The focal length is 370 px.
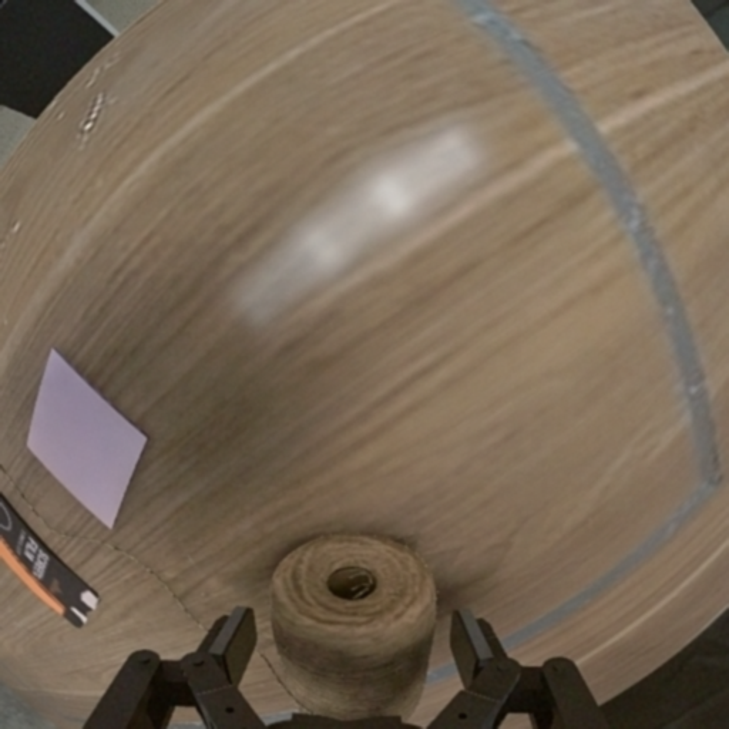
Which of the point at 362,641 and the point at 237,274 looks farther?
the point at 237,274

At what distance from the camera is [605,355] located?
0.15 metres

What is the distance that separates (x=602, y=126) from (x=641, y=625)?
1.211 feet

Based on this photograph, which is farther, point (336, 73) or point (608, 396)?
point (608, 396)

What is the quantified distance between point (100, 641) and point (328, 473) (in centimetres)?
29.9

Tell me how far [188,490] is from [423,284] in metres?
0.15

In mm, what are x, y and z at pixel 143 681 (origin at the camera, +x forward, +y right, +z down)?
(68, -68, 97)

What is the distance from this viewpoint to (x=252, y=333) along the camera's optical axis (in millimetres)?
149

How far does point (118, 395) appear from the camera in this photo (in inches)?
6.09

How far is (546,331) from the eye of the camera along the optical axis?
0.15m

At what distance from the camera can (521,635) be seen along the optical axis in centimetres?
18.8

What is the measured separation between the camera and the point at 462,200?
0.451ft

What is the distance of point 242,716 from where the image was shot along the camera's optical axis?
61 mm

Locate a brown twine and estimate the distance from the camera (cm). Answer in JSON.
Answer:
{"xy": [366, 631], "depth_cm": 10.4}

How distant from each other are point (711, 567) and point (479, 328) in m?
0.33

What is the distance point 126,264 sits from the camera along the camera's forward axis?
0.14 meters

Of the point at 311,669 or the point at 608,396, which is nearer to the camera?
the point at 311,669

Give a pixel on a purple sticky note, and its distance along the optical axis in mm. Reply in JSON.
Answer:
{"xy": [70, 405], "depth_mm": 153}

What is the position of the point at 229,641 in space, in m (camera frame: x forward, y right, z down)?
(0.101, -0.049, 0.100)
